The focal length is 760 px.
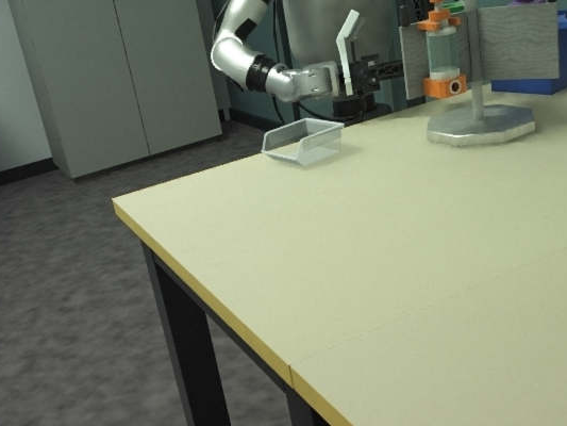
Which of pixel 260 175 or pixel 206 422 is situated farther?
pixel 206 422

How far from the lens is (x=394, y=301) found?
720mm

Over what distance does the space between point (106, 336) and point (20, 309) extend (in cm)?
48.5

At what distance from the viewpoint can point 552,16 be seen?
1.046 metres

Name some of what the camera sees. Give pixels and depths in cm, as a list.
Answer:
- clear plastic container (305,143): 113.4 cm
- pump bottle (445,52): 106.0 cm
- stand (500,55): 110.9 cm

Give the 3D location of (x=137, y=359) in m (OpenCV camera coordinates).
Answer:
(-0.434, 0.436, 2.268)

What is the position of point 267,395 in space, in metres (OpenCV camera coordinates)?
(-0.042, 0.475, 1.986)

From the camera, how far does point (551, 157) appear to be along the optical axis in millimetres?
1012

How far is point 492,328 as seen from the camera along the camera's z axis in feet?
2.130

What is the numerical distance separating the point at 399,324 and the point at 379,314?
27 mm

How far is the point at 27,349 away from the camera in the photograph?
2.440m

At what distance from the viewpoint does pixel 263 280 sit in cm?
80.9

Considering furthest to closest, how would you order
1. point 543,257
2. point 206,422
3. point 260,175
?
point 206,422 → point 260,175 → point 543,257

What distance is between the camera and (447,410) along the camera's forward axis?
1.828ft

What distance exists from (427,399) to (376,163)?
1.893 ft

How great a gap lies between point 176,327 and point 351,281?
47.6cm

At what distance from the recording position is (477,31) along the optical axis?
3.642 feet

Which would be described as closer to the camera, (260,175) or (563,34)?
(260,175)
